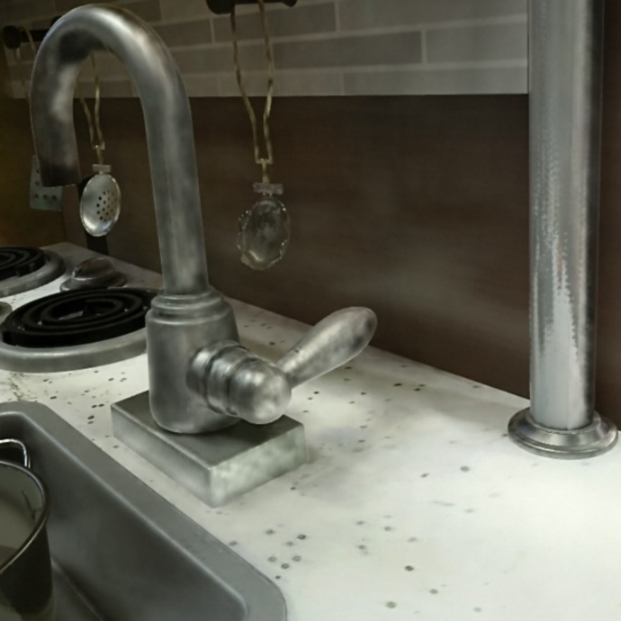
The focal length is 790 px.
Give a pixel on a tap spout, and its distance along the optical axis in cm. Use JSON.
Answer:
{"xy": [141, 60], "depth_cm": 30.9}

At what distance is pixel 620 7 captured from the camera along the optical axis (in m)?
0.297

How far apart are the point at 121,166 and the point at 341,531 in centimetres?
44.7

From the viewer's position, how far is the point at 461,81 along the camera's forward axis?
33.4cm

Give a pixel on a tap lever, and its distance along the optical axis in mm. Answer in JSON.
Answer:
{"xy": [336, 340], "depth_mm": 332}

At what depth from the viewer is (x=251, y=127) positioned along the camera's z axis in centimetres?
50.0

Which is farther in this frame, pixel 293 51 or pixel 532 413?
pixel 293 51

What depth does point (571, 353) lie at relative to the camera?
325 mm

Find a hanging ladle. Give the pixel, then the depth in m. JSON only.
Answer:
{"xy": [265, 218], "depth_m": 0.429}

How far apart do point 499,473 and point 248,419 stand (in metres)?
0.105

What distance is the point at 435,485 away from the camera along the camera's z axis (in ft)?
1.051

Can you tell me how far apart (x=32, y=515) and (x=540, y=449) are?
23.3cm

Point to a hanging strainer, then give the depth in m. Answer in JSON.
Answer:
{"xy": [93, 185], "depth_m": 0.568}

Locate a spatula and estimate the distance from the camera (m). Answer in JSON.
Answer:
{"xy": [36, 202], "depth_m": 0.631}

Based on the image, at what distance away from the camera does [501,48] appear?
1.031ft

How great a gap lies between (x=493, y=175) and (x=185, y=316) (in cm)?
15.5

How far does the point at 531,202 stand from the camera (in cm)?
31.7

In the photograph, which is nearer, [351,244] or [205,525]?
[205,525]

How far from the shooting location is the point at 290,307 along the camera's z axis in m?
0.521

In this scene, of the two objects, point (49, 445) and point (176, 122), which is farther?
point (49, 445)

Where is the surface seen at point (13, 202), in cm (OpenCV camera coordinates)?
(-28.6, -10.4, 75.9)

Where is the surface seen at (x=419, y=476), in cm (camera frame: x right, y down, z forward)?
(4.5, 6.9, 32.8)
